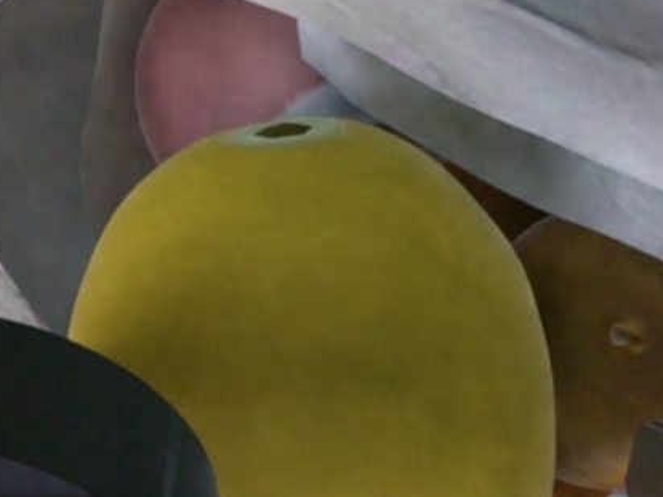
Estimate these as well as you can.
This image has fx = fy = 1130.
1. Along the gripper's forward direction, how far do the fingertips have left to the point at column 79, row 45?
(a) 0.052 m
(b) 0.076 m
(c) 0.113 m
(c)
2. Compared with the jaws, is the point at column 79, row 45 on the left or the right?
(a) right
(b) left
(b)
